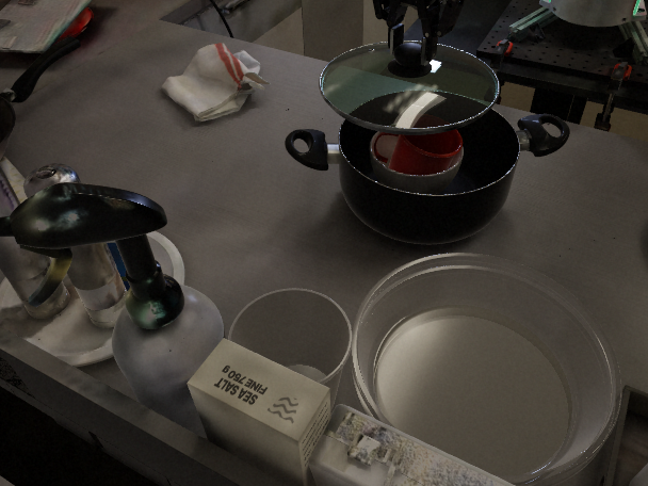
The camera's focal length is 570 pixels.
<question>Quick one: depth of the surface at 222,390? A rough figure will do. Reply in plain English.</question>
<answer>Depth: 44 centimetres.</answer>
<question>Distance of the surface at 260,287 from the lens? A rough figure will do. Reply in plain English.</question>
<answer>The camera is 73 centimetres from the surface at 260,287.</answer>
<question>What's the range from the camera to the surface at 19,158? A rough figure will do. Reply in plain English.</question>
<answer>It's 94 centimetres away.</answer>
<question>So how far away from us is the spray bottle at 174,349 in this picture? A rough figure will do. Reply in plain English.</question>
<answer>49 centimetres from the camera.</answer>
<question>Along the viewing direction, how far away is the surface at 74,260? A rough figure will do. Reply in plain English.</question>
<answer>Somewhere near 60 centimetres.</answer>
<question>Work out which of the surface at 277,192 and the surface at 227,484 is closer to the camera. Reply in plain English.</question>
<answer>The surface at 227,484, by the look of it.</answer>
